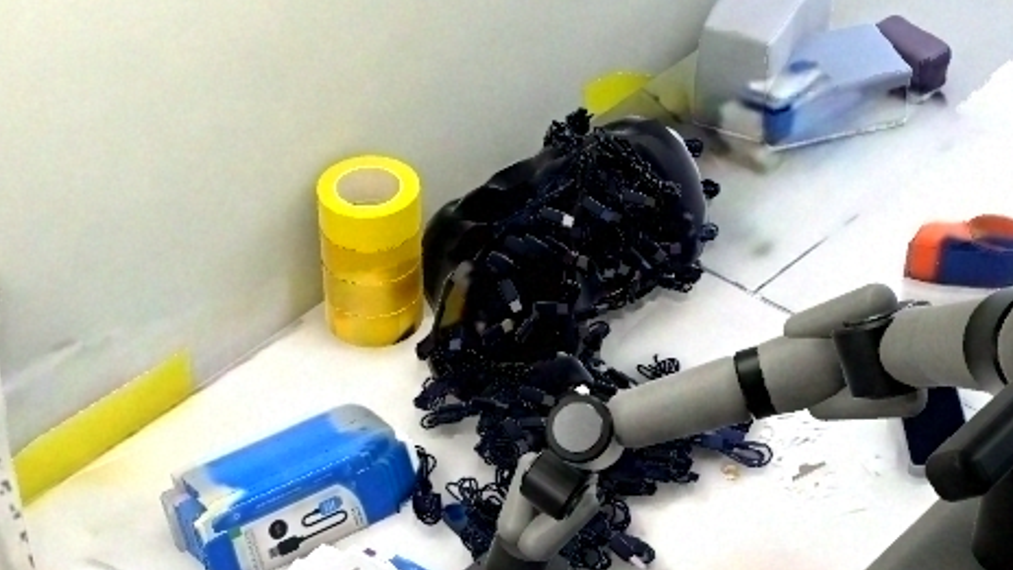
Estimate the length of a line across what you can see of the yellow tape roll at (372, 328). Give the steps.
Actual size ≈ 11.5 cm
Opposite edges: (327, 325), (423, 314)
Size in pixels = √((423 - 327)² + (325 - 314)²) = 97 px
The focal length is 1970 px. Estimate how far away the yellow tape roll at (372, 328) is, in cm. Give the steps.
Distance from the camera = focal length × actual size / size in pixels = 1970 × 11.5 / 97 = 233.6 cm
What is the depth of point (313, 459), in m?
2.094
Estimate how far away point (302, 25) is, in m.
2.163
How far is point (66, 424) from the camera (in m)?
2.164
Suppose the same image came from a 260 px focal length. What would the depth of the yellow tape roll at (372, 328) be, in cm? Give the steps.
Distance from the camera = focal length × actual size / size in pixels = 260 × 11.5 / 97 = 30.8 cm
